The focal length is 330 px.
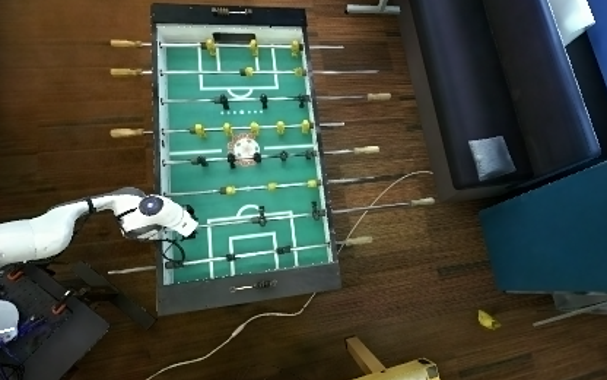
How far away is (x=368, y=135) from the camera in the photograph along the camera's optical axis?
2.56 meters

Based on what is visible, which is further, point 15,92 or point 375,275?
point 15,92

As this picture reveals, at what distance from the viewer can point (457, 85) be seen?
2057mm

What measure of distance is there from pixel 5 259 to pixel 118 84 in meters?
1.93

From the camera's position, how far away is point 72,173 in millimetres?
2384

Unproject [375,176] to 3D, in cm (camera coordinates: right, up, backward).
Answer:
(58.2, 10.7, -246.8)

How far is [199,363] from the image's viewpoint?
6.802 ft

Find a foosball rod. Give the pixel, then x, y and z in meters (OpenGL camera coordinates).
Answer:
(295,44), at (-0.017, 0.743, -1.742)

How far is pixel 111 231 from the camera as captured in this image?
2.29 meters

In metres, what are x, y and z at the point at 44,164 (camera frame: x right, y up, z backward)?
(-1.592, 0.152, -2.393)

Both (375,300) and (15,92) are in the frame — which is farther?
(15,92)

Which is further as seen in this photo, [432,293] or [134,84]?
[134,84]

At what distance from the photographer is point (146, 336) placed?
6.927 ft

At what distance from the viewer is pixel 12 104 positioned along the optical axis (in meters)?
2.50

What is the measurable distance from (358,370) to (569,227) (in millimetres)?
1568

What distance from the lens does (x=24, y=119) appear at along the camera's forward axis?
247.4 cm

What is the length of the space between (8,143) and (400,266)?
2.67m

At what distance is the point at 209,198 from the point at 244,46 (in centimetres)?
78.5
